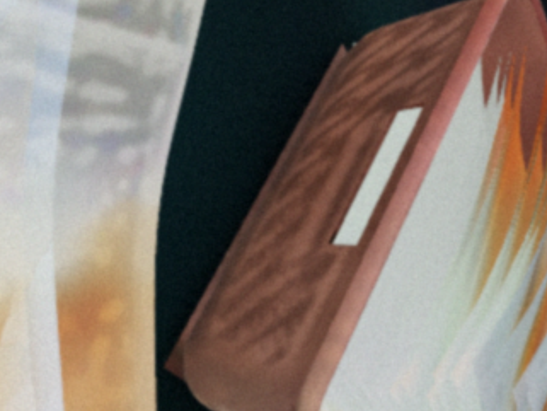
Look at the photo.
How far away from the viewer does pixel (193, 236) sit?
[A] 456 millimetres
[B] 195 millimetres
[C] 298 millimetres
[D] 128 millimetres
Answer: C
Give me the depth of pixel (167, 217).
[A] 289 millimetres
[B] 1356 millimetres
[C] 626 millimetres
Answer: A
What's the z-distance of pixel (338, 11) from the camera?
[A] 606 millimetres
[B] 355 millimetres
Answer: B
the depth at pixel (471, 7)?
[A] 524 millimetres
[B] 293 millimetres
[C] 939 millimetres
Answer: B
